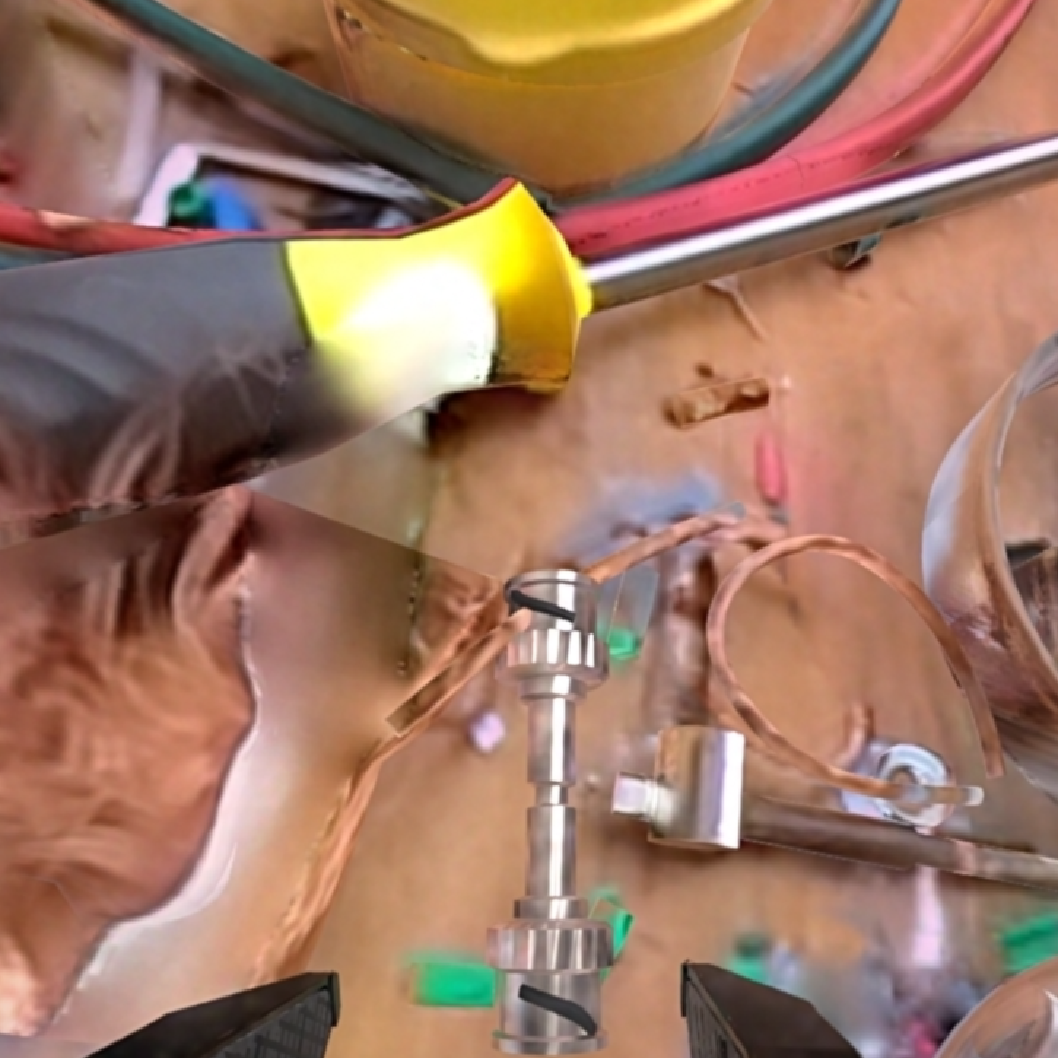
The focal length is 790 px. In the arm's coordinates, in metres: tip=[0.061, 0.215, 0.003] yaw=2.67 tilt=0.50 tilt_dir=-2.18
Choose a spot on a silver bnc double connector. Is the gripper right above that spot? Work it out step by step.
Silver bnc double connector: at (550, 680)
Where the gripper would land: (523, 945)
Offset right in the image ~ 0.003 m
Offset up in the image ~ 0.030 m
Image right, in the arm's axes = (cos(yaw), sin(yaw)) = (cos(2.67), sin(2.67)) = (-0.891, 0.454)
Image up, in the arm's axes = (-sin(yaw), cos(yaw)) = (-0.454, -0.891)
Move = offset right * image right + offset up * image up = 0.003 * (-0.891, 0.454) + 0.030 * (-0.454, -0.891) = (-0.016, -0.025) m
New position = tip + move = (0.061, 0.215) + (-0.016, -0.025) = (0.045, 0.190) m
Distance to move = sqrt((-0.016)**2 + (-0.025)**2) = 0.030 m
Lined up (within 0.02 m)? 0.030 >= 0.02, so no
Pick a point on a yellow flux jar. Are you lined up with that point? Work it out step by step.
Yellow flux jar: at (666, 89)
Where the gripper would land: (523, 945)
Offset right in the image ~ 0.019 m
Offset up in the image ~ 0.115 m
Image right, in the arm's axes = (cos(yaw), sin(yaw)) = (cos(2.67), sin(2.67)) = (-0.891, 0.454)
Image up, in the arm's axes = (-sin(yaw), cos(yaw)) = (-0.454, -0.891)
Move = offset right * image right + offset up * image up = 0.019 * (-0.891, 0.454) + 0.115 * (-0.454, -0.891) = (-0.069, -0.094) m
New position = tip + move = (0.061, 0.215) + (-0.069, -0.094) = (-0.008, 0.121) m
Distance to move = sqrt((-0.069)**2 + (-0.094)**2) = 0.117 m
Lined up (within 0.02 m)? 0.117 >= 0.02, so no
